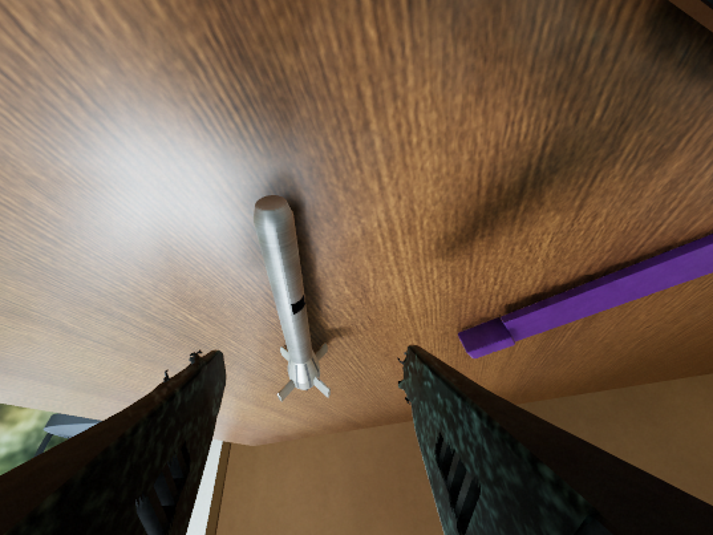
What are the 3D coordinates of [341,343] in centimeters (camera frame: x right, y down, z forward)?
(-1.2, 4.6, 16.3)

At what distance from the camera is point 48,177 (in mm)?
59

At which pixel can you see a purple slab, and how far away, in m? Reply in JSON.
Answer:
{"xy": [680, 268], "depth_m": 0.135}

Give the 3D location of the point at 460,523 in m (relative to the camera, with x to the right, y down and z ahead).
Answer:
(0.024, 0.062, 0.069)

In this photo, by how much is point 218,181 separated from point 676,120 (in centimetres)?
13.1

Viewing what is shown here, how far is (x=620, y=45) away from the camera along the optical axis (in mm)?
62

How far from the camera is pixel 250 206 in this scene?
0.077 meters

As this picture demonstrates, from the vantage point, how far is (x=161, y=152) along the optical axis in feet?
0.198

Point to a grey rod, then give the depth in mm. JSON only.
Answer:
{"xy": [270, 209], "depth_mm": 68}

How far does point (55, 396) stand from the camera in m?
0.168

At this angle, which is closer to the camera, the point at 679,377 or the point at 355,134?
the point at 355,134

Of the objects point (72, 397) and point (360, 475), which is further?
point (360, 475)

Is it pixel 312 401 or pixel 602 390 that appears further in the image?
pixel 602 390

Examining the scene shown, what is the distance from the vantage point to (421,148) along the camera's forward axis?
7.3 cm

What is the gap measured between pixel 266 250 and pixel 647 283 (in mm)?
180

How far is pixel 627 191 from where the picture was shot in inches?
3.91

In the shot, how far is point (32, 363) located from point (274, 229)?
0.184 m

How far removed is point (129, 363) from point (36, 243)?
10.3 centimetres

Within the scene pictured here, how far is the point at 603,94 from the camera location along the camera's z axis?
7.1 centimetres
